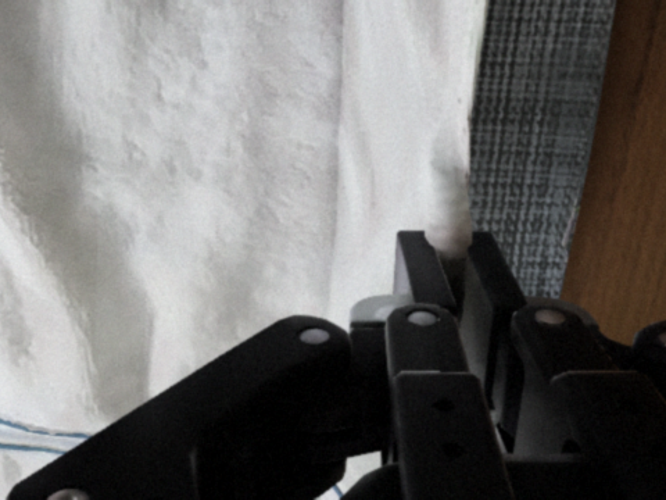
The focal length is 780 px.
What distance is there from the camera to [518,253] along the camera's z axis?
0.264m

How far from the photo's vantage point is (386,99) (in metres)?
0.202

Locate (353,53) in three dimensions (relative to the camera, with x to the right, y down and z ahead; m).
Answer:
(0.006, -0.055, 0.219)

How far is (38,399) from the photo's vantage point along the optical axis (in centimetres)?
27.7

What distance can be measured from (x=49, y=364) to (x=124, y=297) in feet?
0.123

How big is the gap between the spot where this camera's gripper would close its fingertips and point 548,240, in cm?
10.0

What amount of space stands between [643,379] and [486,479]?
32 millimetres

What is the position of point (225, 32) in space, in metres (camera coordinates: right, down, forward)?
(-0.032, -0.064, 0.228)

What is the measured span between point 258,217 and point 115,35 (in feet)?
0.230

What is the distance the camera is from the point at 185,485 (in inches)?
3.52

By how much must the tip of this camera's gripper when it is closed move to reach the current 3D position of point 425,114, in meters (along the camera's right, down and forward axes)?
(-0.003, -0.036, 0.002)

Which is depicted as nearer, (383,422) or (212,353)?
(383,422)

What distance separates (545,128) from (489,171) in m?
0.022

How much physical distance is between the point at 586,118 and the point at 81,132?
15.9cm

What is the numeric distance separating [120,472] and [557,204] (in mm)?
196

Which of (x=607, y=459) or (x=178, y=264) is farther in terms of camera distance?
(x=178, y=264)

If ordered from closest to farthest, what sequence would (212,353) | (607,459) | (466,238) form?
(607,459) < (466,238) < (212,353)

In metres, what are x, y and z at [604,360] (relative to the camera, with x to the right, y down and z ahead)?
(0.040, 0.016, 0.117)

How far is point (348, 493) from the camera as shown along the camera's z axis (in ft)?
0.311

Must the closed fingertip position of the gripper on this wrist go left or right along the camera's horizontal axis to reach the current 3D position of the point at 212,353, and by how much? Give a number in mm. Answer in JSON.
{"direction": "left", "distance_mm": 66}

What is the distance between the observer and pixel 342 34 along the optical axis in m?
0.223

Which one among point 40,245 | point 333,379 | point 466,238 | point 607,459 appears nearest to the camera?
point 607,459

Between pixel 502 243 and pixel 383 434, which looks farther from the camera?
pixel 502 243

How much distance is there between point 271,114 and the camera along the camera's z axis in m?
0.235

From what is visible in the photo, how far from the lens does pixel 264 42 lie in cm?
22.7

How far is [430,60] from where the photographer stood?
0.173 m

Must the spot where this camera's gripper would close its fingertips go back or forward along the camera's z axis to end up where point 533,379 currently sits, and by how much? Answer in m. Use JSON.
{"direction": "back", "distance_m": 0.056}
